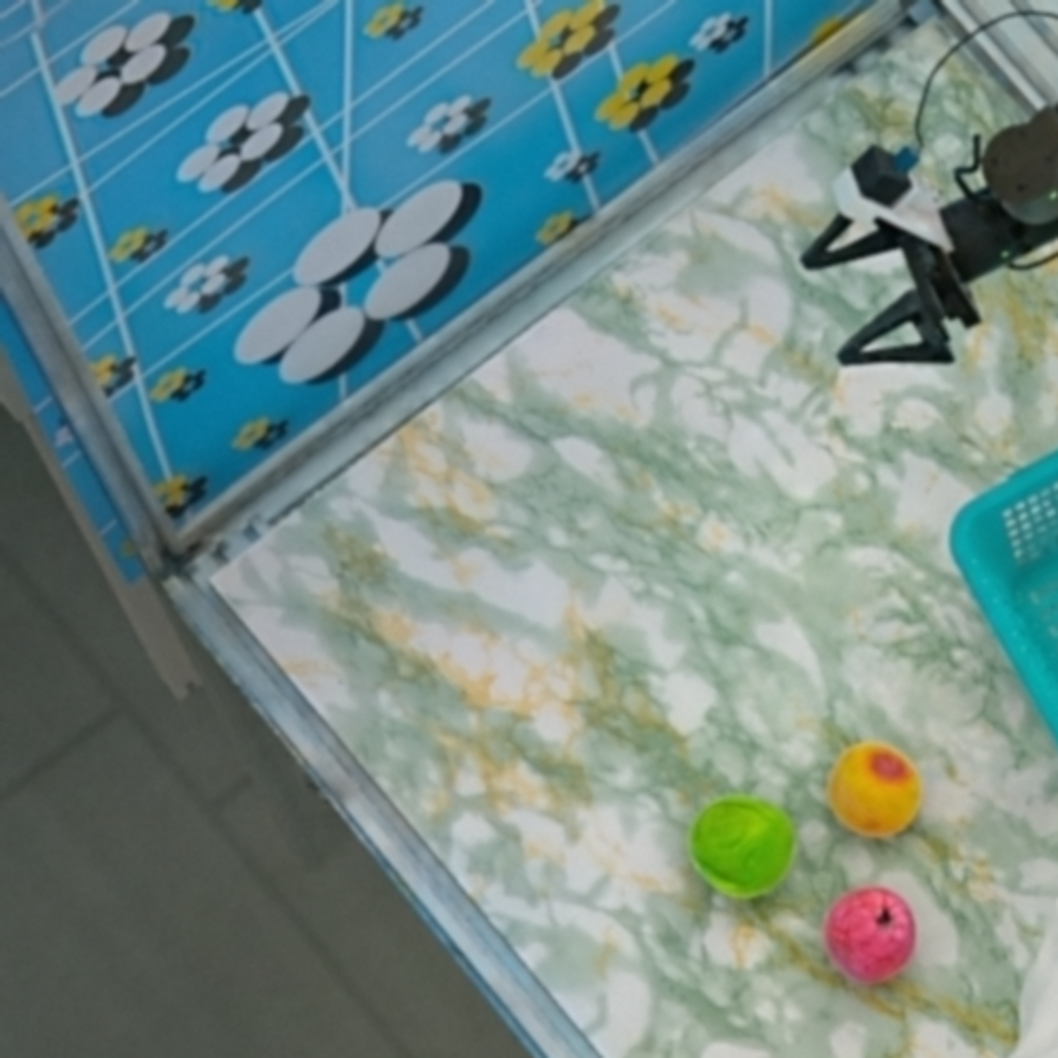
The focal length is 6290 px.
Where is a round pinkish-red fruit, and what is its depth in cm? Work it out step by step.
Position in the image: (865, 931)
Edge pixels: (869, 886), (869, 983)
Size in the image = 983 - 886 = 97 px
Real size ≈ 7.0 cm
Depth = focal length * real size / size in the image = 6290 * 7.0 / 97 = 453.9 cm
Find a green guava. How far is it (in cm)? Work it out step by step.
Position in the image: (759, 846)
Edge pixels: (688, 845), (794, 845)
Size in the image = 794 - 688 = 106 px
Real size ≈ 7.7 cm
Depth = focal length * real size / size in the image = 6290 * 7.7 / 106 = 456.9 cm
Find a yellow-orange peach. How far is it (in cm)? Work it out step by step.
Position in the image: (876, 801)
Edge pixels: (840, 756), (907, 824)
Size in the image = sqrt((907 - 840)^2 + (824 - 756)^2) = 95 px
Real size ≈ 7.0 cm
Depth = focal length * real size / size in the image = 6290 * 7.0 / 95 = 463.5 cm
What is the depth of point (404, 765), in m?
4.65
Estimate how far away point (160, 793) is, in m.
5.45
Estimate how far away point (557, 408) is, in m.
4.72
